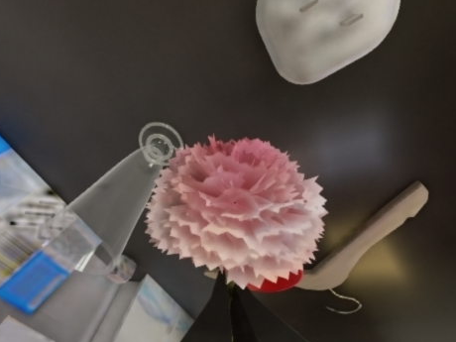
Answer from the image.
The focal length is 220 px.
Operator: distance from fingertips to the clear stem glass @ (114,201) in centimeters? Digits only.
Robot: 8.6
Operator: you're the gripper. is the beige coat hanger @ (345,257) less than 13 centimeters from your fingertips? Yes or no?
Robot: no
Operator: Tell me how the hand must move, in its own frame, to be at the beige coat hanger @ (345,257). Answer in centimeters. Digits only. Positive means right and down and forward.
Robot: (17.5, 9.3, 13.7)
